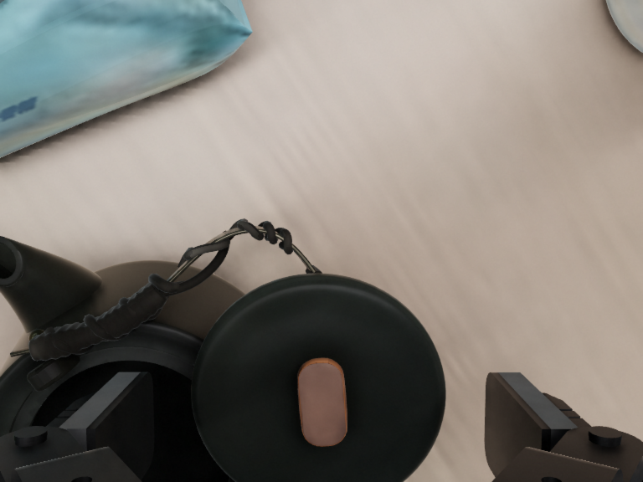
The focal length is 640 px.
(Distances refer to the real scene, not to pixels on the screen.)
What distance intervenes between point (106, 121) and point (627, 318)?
20.4 cm

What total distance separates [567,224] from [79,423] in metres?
0.188

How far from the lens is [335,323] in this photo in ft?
0.486

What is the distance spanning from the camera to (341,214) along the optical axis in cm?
22.9

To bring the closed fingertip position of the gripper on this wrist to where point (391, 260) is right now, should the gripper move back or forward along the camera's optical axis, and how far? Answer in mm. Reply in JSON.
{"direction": "forward", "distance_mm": 80}

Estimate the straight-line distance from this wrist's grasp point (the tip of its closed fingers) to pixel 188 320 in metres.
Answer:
0.043

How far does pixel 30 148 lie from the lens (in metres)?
0.215

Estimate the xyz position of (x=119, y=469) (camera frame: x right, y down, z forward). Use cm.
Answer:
(-2.6, 2.9, 8.2)

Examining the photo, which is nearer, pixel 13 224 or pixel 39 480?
pixel 39 480

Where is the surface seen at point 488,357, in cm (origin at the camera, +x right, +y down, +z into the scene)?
(6.3, 4.4, 24.1)

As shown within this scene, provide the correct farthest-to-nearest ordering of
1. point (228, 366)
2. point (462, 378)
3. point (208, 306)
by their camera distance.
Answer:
point (462, 378)
point (208, 306)
point (228, 366)

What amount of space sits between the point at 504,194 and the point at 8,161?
17.3 cm

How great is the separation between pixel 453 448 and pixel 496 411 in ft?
0.365

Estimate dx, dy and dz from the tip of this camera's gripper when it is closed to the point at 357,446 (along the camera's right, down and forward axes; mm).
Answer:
(9, 10, 2)

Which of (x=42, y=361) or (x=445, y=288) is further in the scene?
(x=445, y=288)

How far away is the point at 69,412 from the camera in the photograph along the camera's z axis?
0.429 ft

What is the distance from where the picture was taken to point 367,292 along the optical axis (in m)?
0.147

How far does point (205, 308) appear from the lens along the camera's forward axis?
0.182 m

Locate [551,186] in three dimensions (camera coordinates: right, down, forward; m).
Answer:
(0.085, -0.020, 0.236)

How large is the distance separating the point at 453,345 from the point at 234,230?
114 millimetres

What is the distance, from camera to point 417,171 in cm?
23.0

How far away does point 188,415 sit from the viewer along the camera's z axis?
0.225 m

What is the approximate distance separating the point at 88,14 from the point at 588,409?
0.220 meters

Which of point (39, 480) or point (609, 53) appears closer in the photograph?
point (39, 480)

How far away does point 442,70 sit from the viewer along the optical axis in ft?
0.747

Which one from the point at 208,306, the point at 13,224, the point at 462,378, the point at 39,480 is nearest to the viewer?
the point at 39,480

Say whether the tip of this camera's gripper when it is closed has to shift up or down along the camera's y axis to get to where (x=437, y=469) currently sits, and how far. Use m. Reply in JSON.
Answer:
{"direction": "down", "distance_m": 0.047}
